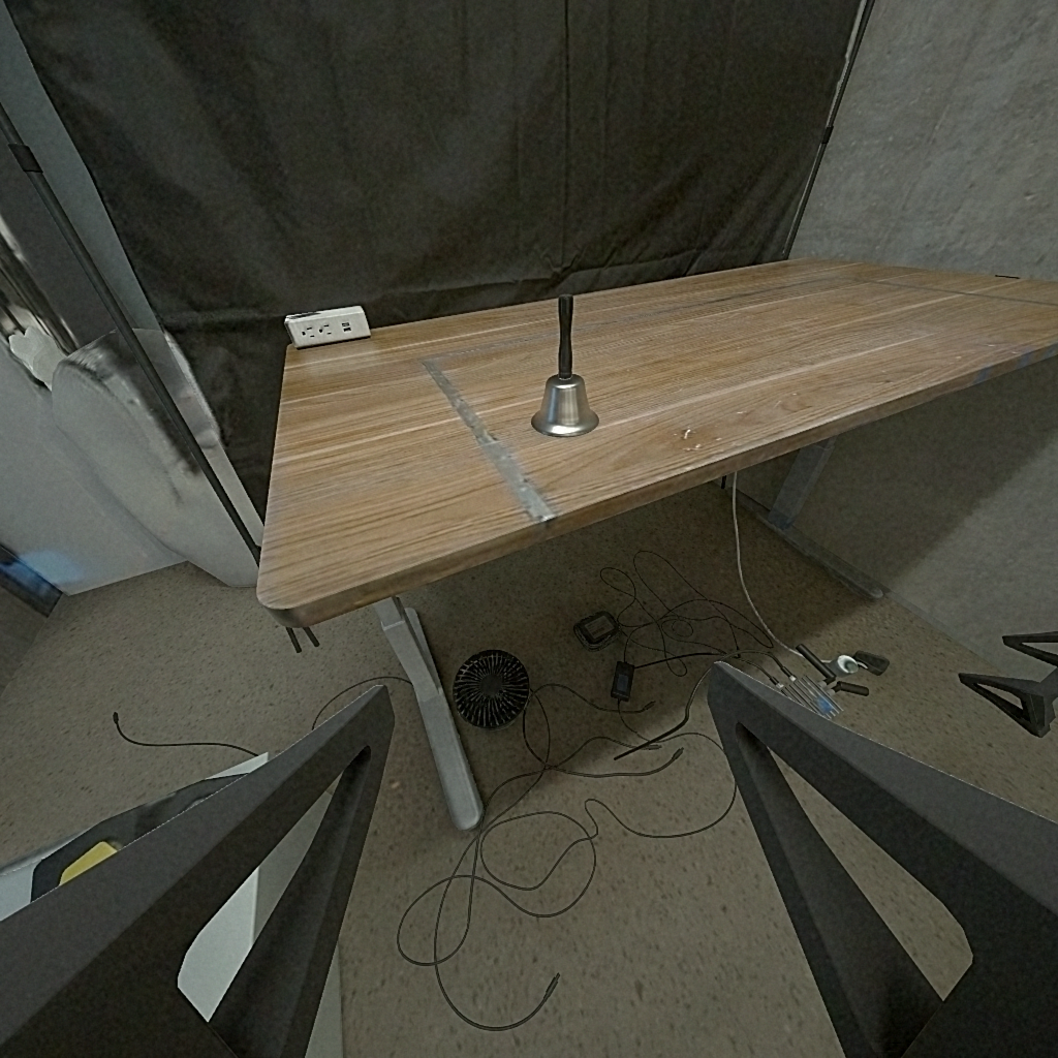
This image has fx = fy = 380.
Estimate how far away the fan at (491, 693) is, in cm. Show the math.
Real span ≈ 20.6 cm
Edges: (491, 650), (491, 731)
Span in the image = 731 - 650 = 81 px
Depth = focal length · real span / span in the image = 380 · 20.6 / 81 = 96.6 cm
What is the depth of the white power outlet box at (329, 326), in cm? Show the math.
Real span ≈ 13.8 cm
Edges: (289, 333), (366, 320)
Span in the image = √((366 - 289)² + (333 - 320)²) = 78 px
Depth = focal length · real span / span in the image = 380 · 13.8 / 78 = 67.2 cm
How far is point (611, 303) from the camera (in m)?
0.86
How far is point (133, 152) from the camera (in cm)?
58.2
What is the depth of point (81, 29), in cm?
51.0
